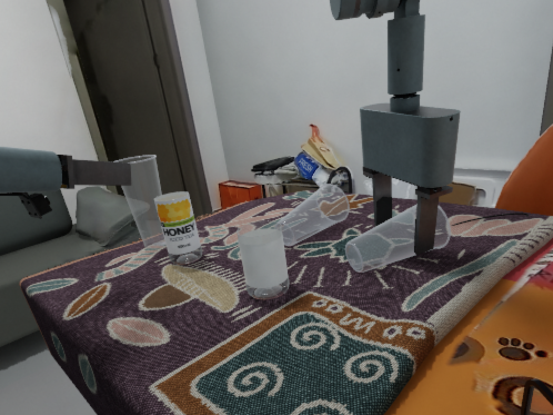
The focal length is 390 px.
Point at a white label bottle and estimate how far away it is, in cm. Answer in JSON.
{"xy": [263, 283], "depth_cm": 51.8}
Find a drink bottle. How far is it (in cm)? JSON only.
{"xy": [187, 248], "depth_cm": 67.1}
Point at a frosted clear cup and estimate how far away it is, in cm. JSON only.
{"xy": [375, 248], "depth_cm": 54.6}
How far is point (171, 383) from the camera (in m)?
0.395
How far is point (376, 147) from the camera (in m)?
0.541
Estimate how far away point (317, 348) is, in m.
0.416
